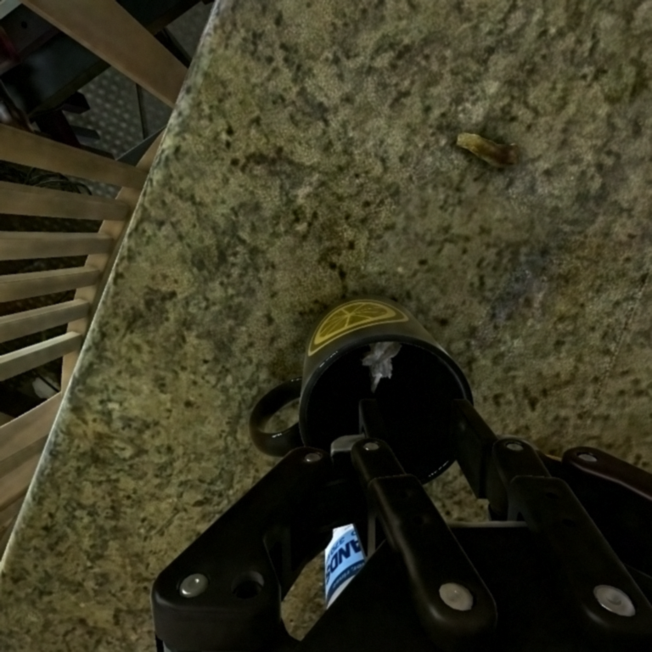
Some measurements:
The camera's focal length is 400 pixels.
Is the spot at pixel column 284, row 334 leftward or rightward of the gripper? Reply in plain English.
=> The spot at pixel column 284, row 334? left.
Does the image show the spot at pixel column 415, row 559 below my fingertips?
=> Yes.
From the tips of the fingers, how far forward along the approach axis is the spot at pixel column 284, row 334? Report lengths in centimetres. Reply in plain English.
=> 11.6 centimetres.
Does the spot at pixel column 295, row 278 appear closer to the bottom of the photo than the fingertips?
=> No.
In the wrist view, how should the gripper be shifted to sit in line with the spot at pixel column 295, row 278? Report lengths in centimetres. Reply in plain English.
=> Translate 5.9 centimetres left and 4.9 centimetres up.
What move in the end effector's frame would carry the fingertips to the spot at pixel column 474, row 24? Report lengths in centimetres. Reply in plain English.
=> Move 4.8 centimetres right, 19.6 centimetres up and 11.0 centimetres forward.
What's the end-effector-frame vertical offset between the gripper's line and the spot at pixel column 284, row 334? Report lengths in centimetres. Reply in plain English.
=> Offset is 0.9 centimetres up.
